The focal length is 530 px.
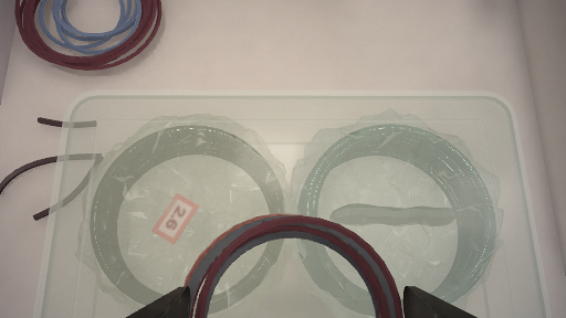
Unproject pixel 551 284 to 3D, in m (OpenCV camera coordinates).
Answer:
(0.094, 0.044, 0.185)

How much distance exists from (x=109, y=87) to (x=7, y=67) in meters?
0.043

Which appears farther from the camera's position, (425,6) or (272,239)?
(425,6)

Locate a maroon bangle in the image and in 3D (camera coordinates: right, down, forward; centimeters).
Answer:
[291,219], at (0.2, 1.5, 12.9)

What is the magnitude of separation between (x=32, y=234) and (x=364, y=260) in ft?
0.395

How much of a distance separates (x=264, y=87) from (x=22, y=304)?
0.383 ft

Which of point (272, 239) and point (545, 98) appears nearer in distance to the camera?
point (272, 239)

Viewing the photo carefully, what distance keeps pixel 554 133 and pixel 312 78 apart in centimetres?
9.3

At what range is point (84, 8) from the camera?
0.728 feet

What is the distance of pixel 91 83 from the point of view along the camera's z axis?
0.210m

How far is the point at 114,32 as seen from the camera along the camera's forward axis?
0.690 feet

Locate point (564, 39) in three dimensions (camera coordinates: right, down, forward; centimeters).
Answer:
(10.4, -4.4, 19.5)

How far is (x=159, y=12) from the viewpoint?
21.4 cm

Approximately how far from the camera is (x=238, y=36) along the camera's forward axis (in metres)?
0.218

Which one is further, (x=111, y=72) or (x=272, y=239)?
(x=111, y=72)

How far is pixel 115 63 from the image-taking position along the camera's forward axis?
0.674ft

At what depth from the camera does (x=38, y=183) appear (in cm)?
19.5

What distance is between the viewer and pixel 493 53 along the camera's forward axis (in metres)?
0.217
